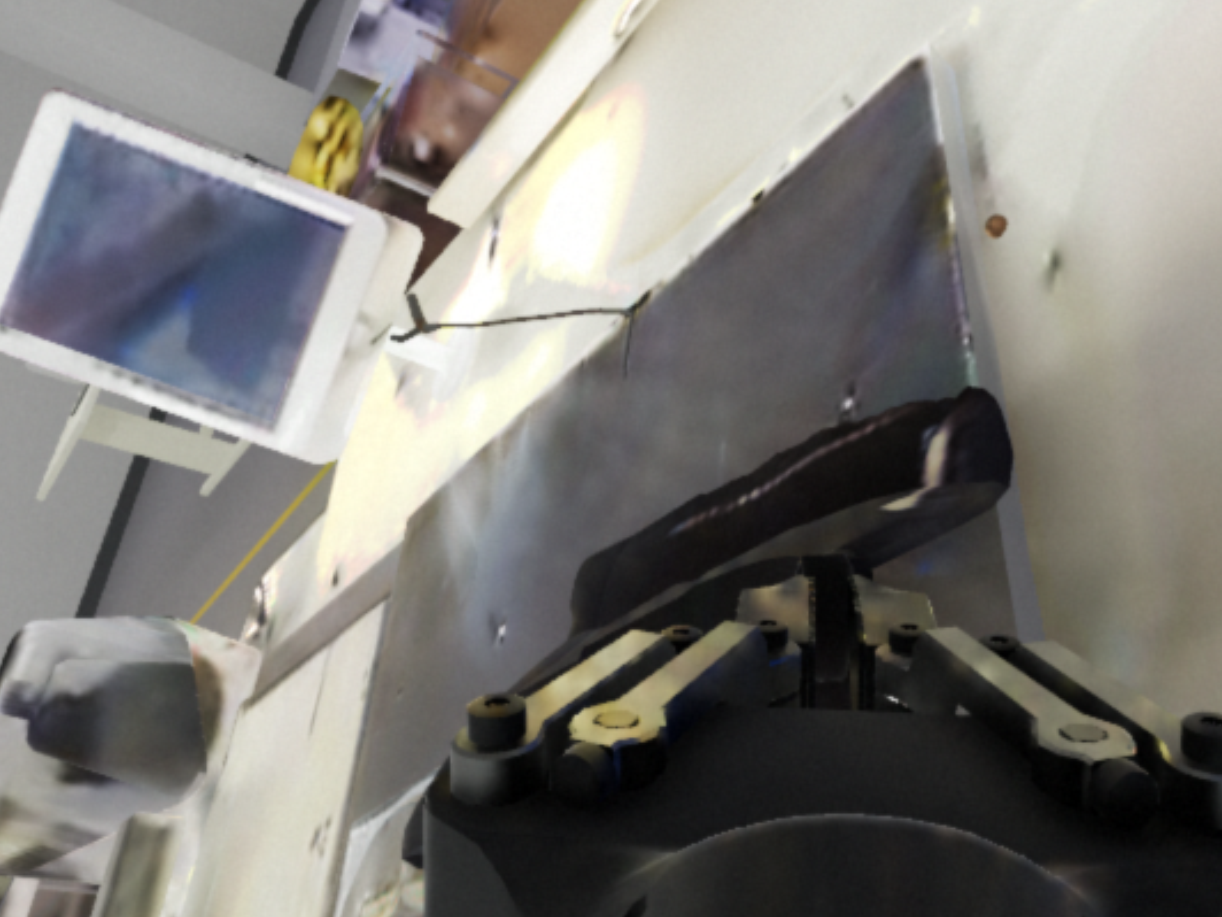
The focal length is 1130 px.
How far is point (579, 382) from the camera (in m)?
0.572
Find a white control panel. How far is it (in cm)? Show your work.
Position in the image: (269, 316)
Edge pixels: (183, 417), (278, 172)
Size in pixels = sqrt((278 - 183)^2 + (417 - 172)^2) = 263 px
Physical size ≈ 15.2 cm
Distance from the camera = focal length * physical size / size in pixels = 1130 * 15.2 / 263 = 65.3 cm
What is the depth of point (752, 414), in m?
0.426
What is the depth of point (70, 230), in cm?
65.4
